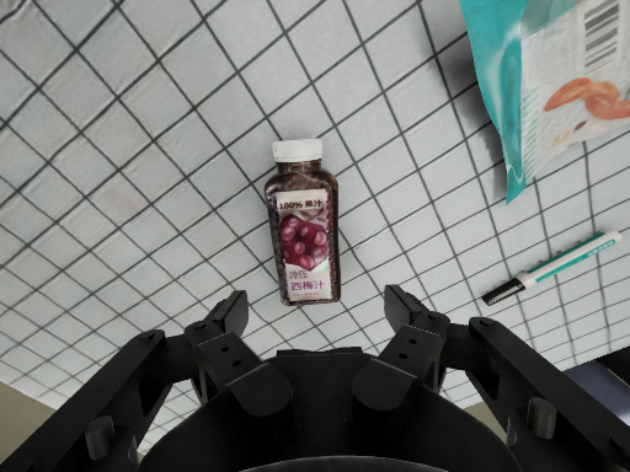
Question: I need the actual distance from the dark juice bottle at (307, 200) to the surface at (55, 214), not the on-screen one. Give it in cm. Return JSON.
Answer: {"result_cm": 25.6}

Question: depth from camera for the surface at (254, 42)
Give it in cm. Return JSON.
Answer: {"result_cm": 18.3}

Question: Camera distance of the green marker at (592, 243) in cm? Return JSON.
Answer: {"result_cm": 25.6}

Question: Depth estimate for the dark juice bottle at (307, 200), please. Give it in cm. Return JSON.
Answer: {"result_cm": 19.6}

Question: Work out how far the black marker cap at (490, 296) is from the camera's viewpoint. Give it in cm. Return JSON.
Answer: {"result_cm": 28.3}

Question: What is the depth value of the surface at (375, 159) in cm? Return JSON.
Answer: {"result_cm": 22.2}

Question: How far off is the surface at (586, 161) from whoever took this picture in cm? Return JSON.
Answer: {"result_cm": 22.8}

